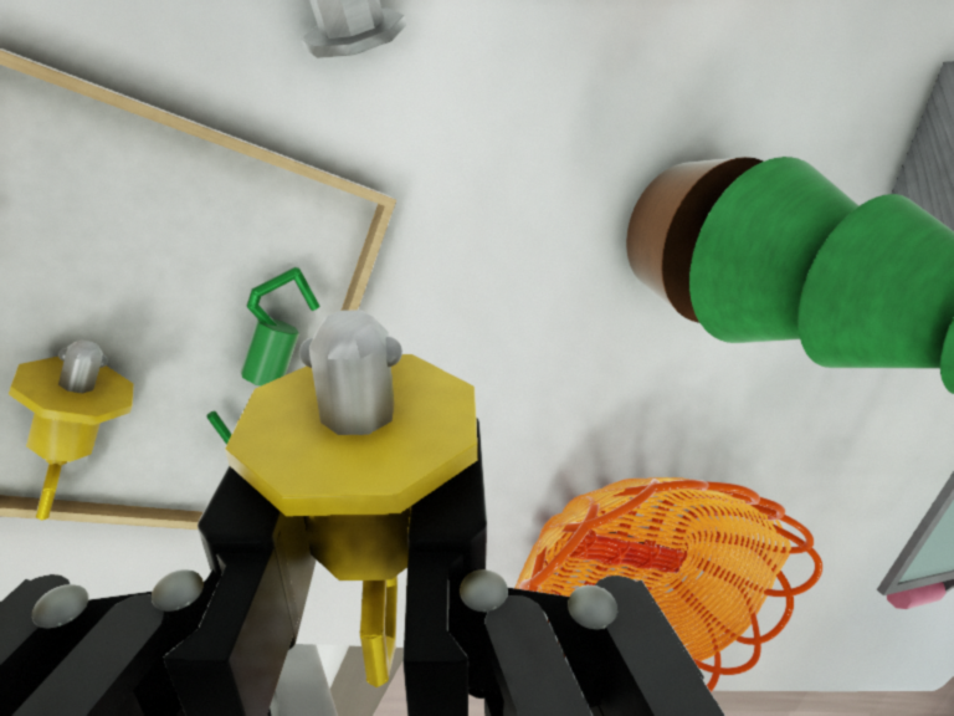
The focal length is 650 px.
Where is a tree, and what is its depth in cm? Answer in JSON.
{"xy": [886, 281], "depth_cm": 17.0}
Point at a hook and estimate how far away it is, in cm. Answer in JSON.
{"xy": [277, 335], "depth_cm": 19.0}
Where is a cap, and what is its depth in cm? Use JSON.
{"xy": [345, 415], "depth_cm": 7.0}
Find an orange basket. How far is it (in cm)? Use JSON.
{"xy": [702, 622], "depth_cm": 34.9}
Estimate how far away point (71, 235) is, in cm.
16.9
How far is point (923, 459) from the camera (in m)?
0.428
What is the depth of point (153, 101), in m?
0.171
